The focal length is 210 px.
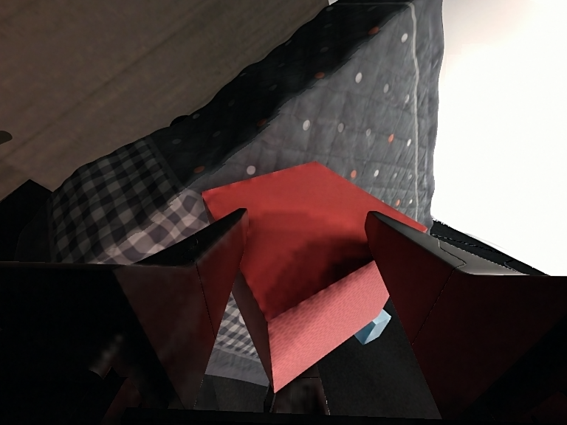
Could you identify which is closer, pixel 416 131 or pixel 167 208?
pixel 167 208

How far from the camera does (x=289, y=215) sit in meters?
0.122

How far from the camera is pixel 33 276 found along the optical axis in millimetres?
34

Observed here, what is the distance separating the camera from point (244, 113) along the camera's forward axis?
0.660 ft

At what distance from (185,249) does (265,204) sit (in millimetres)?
73

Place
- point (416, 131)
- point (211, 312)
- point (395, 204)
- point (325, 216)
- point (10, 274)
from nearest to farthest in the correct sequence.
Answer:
point (10, 274)
point (211, 312)
point (325, 216)
point (416, 131)
point (395, 204)

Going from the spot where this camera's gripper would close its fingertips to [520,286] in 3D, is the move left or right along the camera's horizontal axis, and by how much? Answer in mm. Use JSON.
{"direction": "right", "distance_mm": 35}

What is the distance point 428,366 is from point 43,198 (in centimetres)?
96.8

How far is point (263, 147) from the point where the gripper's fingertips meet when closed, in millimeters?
103

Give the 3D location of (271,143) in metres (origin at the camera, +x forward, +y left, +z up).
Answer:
(0.187, 0.011, 0.062)

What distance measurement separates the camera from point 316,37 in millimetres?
230

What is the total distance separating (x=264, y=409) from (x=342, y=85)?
32.8 centimetres

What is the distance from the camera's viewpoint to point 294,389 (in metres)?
0.144

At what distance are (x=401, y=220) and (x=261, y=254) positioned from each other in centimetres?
8.1

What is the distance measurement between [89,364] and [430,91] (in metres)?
0.368

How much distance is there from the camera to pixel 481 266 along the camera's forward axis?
5.7 centimetres

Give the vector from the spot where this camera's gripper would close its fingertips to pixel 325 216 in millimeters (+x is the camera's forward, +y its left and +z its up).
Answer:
(13, -13, 1)

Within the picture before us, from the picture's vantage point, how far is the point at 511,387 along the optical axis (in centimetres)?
4.7

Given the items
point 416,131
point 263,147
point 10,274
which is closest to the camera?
point 10,274

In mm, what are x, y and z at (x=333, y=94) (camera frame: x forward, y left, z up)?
(196, -47, 111)

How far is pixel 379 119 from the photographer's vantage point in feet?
0.791

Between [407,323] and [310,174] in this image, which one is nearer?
[407,323]

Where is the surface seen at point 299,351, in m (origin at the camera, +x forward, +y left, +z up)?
(0.114, -0.009, -0.076)

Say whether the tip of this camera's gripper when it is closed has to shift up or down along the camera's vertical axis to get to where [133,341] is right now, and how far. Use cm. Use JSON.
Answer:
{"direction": "down", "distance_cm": 2.3}

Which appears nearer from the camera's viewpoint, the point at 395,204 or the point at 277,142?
the point at 277,142

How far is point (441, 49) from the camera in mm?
239

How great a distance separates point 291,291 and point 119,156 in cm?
24.3
